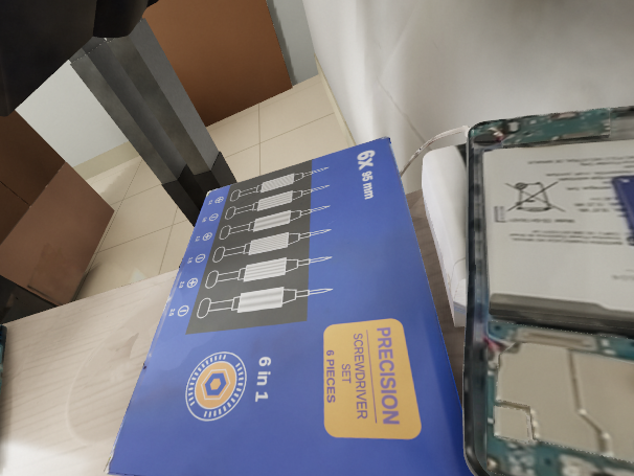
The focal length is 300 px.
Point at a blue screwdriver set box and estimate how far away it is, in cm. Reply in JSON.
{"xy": [279, 362], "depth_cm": 14.1}
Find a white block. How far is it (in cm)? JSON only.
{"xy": [438, 172], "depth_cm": 15.1}
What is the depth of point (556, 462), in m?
0.072
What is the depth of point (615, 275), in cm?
9.0
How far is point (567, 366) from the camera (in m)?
0.081
